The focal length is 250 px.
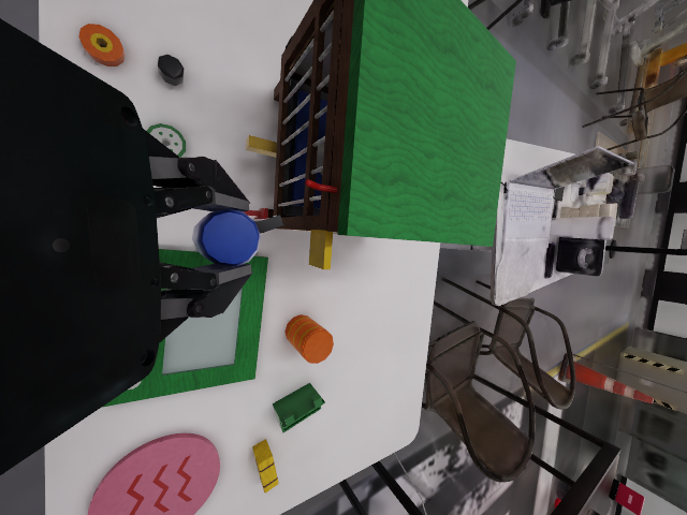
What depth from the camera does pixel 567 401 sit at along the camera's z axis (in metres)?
1.39

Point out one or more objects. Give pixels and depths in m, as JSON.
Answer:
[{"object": "green open container", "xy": [287, 412], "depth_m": 0.346}, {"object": "laptop", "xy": [536, 207], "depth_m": 0.981}, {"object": "blue cylinder", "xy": [232, 244], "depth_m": 0.143}, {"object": "chair", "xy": [480, 426], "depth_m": 1.248}, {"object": "bale", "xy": [269, 472], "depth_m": 0.350}, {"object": "hutch", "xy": [414, 184], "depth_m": 0.187}]

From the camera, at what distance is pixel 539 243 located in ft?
3.34

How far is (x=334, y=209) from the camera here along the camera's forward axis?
17.0 cm

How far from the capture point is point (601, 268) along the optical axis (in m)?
1.06

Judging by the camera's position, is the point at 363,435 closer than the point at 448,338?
Yes

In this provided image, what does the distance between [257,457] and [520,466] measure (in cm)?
135.7

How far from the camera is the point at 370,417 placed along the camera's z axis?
49.8cm

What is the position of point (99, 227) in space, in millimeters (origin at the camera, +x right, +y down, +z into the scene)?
(-59, -7, 60)

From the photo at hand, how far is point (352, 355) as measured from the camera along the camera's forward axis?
454mm

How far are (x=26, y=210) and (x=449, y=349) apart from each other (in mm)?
1412

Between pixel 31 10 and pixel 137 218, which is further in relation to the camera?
pixel 31 10

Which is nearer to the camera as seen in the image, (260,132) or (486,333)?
(260,132)

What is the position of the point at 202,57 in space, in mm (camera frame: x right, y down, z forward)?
(-161, -229, 285)

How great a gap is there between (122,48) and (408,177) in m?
0.30

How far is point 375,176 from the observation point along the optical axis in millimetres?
164

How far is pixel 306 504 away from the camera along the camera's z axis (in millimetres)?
1412

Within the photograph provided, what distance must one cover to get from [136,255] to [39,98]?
3.7 centimetres
